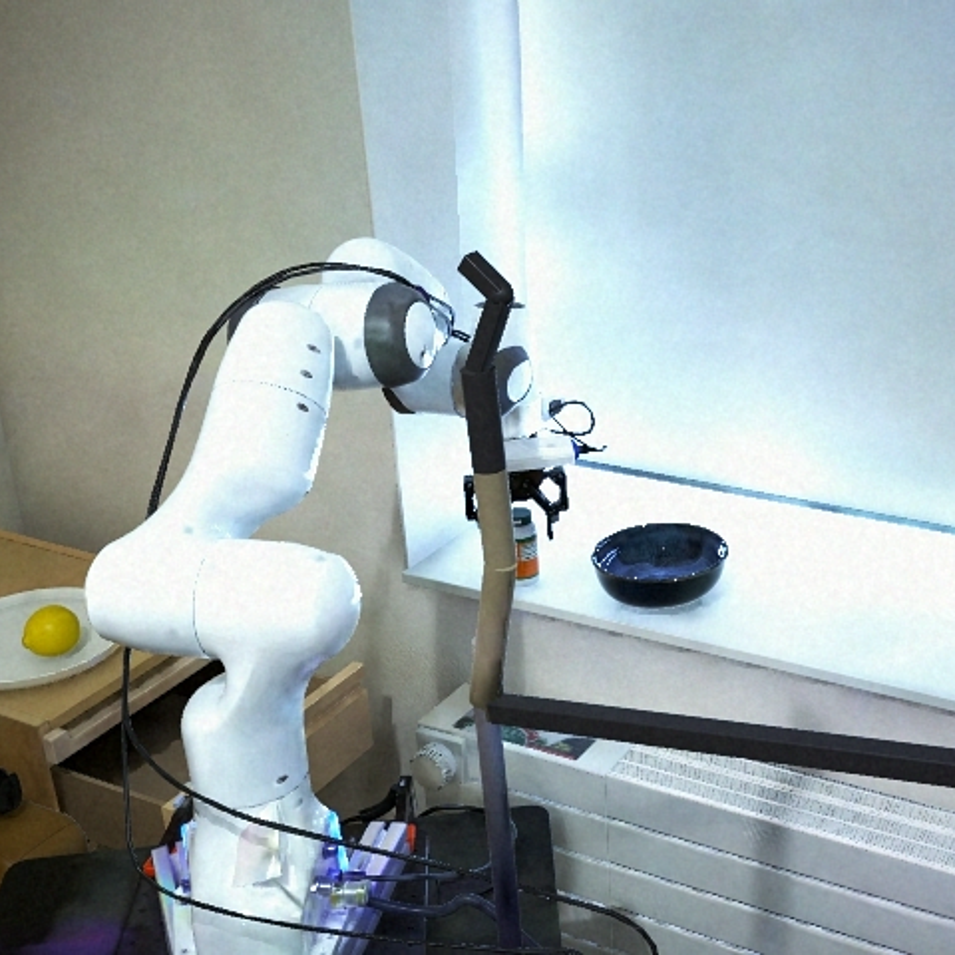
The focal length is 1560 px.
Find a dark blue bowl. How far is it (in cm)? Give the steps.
Position in the image: (653, 564)
Edge pixels: (593, 565), (724, 565)
Apparent size = 724 − 593 = 131 px
Actual size ≈ 17.7 cm
Distance from the camera = focal length × actual size ÷ apparent size = 1560 × 17.7 ÷ 131 = 210.8 cm
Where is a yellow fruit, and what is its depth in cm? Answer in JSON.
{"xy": [54, 635], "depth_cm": 208.5}
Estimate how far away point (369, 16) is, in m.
1.977
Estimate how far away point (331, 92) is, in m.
2.007
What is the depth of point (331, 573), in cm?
137.3
